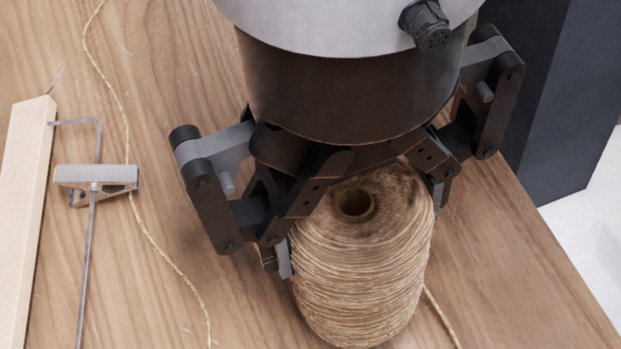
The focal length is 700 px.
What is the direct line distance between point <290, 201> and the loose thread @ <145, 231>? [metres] roughly 0.185 m
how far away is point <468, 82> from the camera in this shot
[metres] roughly 0.275 m
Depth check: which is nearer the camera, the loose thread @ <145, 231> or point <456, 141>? point <456, 141>
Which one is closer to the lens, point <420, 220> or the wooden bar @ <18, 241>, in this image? point <420, 220>
